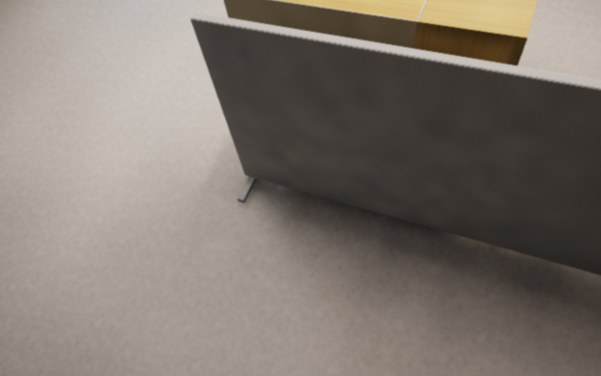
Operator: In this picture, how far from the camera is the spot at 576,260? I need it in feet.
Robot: Roughly 6.7 feet
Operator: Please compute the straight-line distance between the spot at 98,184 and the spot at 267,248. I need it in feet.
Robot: Roughly 3.5 feet
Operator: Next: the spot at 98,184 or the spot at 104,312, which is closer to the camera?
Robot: The spot at 104,312
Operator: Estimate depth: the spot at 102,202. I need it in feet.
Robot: Roughly 8.5 feet
